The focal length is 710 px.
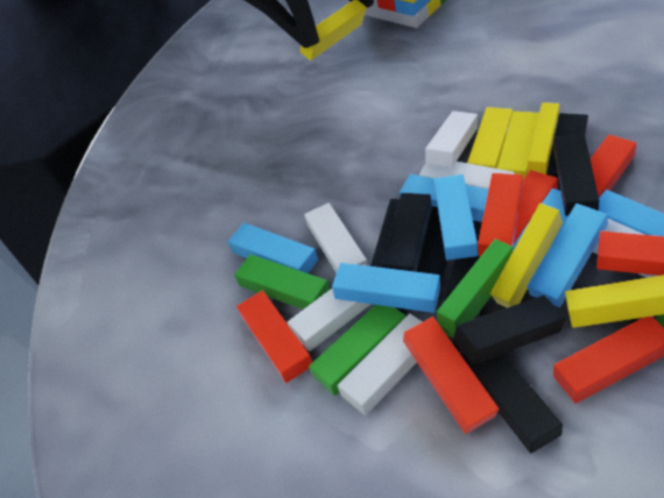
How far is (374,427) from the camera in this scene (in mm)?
322

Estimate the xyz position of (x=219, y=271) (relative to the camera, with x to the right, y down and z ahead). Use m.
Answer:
(-0.064, 0.013, 0.403)

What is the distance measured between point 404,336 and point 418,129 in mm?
170

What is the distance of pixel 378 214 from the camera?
1.336 ft

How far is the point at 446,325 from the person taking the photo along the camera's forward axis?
325 mm

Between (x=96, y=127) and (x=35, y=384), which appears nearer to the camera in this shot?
(x=35, y=384)

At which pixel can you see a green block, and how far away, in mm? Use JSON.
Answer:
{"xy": [283, 280], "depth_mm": 375}

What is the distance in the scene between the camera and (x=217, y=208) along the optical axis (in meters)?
0.44

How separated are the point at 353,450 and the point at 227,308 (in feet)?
0.36

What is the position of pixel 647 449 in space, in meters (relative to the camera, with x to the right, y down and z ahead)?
(0.129, 0.082, 0.292)

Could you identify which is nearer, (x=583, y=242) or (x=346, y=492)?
(x=346, y=492)

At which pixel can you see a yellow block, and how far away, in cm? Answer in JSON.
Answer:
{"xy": [357, 9], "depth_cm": 45.4}

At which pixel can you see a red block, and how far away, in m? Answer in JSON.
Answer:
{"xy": [421, 342], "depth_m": 0.322}

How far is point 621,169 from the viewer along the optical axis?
1.261ft

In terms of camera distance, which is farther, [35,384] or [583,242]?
[35,384]

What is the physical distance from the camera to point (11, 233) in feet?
2.21

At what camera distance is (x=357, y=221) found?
407 millimetres

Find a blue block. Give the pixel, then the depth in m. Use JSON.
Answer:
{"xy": [567, 261], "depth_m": 0.341}

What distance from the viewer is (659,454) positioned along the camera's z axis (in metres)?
0.29

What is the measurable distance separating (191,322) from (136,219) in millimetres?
99

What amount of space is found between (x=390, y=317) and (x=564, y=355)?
0.269 feet
